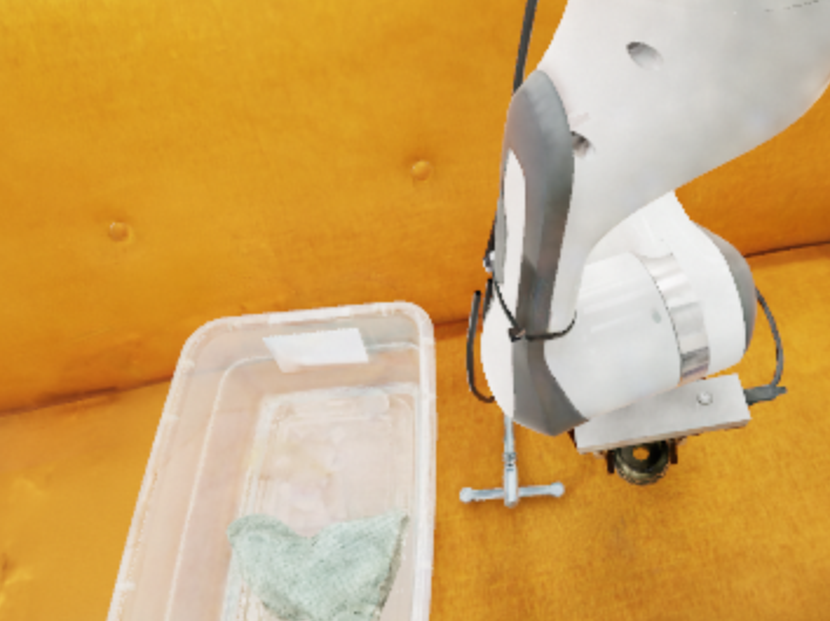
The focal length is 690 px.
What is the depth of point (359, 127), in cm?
74.2
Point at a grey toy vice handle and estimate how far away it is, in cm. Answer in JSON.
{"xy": [509, 486], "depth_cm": 76.1}
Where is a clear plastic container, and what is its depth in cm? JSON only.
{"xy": [345, 383], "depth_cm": 84.2}
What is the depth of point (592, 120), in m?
0.27
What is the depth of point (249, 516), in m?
0.75
